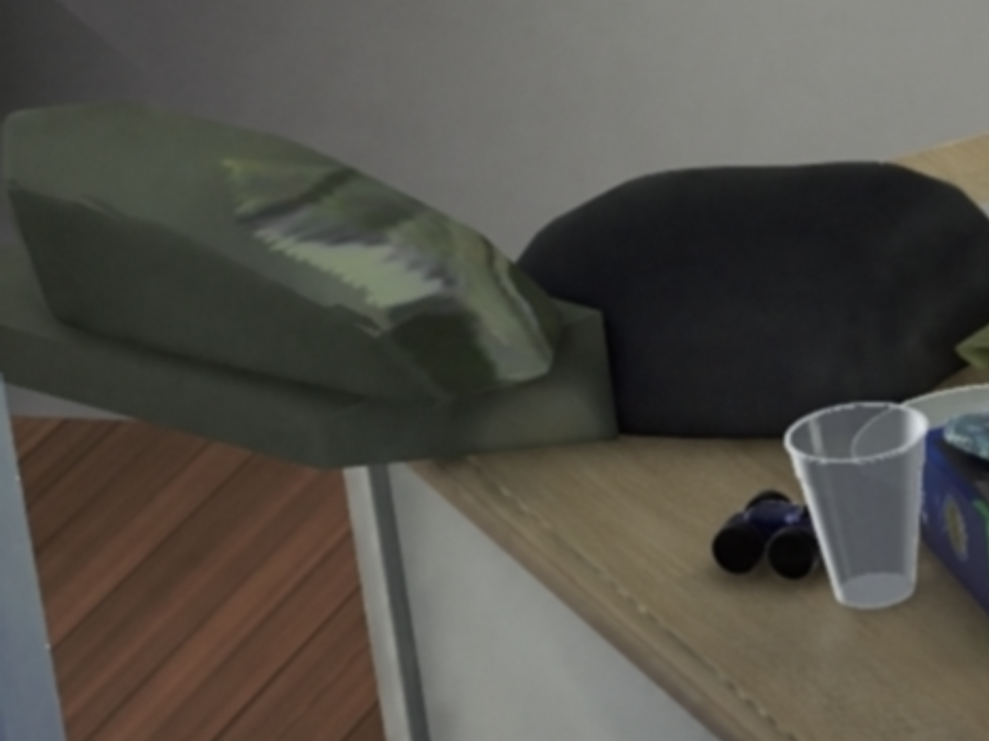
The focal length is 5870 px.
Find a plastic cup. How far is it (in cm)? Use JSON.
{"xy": [862, 505], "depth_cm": 356.3}
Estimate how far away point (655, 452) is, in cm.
386.3
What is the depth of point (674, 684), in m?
3.569
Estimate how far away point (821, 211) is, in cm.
387.5
